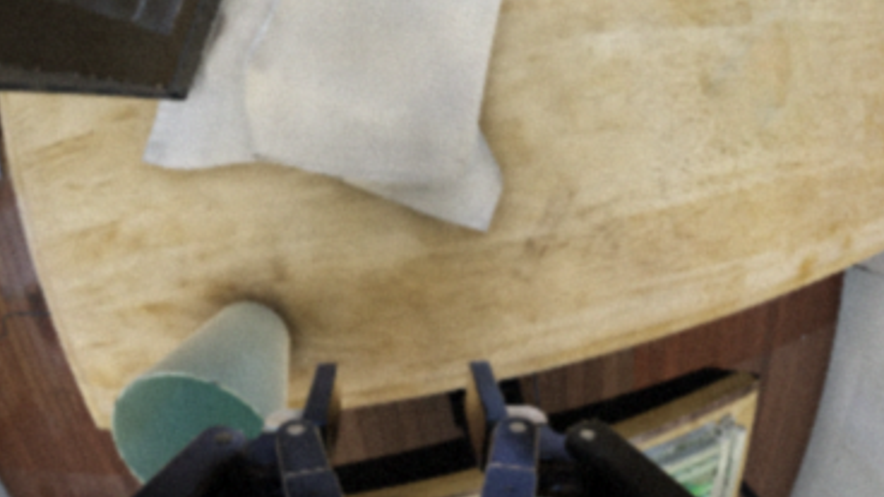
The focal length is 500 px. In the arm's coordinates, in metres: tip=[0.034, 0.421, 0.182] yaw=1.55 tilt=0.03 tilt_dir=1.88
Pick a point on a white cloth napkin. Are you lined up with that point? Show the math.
White cloth napkin: at (291, 68)
Where the gripper would land: (389, 258)
Error right in the image ≈ -0.056 m
Error up in the image ≈ 0.119 m
Image right, in the arm's axes = (cos(yaw), sin(yaw)) = (cos(1.55), sin(1.55)) = (0.021, 1.000)
Image up, in the arm's axes = (-sin(yaw), cos(yaw)) = (-1.000, 0.021)
Move = error right × image right + error up × image up = -0.056 × (0.021, 1.000) + 0.119 × (-1.000, 0.021) = (-0.120, -0.054) m
Target = tip + move = (0.034, 0.421) + (-0.120, -0.054) = (-0.086, 0.367) m
Distance to move = √((-0.120)² + (-0.054)²) = 0.132 m
Lined up (within 0.02 m)? 0.132 ≥ 0.02, so no
